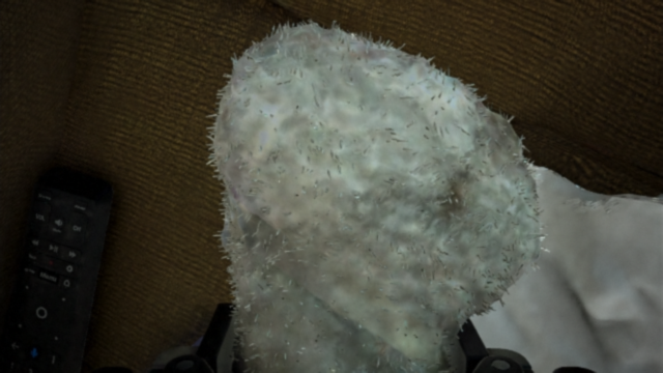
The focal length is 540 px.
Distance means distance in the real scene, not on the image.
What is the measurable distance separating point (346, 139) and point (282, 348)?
6.3 cm

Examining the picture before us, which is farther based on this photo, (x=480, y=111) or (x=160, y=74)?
(x=160, y=74)

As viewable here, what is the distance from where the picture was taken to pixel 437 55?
0.32 metres

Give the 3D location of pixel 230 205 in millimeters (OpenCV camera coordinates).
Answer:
(-33, 6, 175)

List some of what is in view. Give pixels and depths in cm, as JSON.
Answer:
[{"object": "white plush toy", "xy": [390, 154], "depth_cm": 14.5}, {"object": "remote control", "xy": [54, 298], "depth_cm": 33.1}]

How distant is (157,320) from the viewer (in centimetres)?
34.2

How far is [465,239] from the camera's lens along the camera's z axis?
15.7 centimetres

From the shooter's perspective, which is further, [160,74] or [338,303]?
[160,74]

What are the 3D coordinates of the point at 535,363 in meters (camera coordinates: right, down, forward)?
(0.109, 0.095, 0.288)

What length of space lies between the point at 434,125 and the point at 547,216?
0.18 meters

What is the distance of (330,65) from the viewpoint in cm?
14.2

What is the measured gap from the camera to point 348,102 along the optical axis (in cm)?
14.3

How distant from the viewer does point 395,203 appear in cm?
14.8

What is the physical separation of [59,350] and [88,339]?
0.03m

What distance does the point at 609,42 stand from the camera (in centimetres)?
29.1

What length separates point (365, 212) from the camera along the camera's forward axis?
147 millimetres

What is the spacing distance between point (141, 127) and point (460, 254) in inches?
9.47
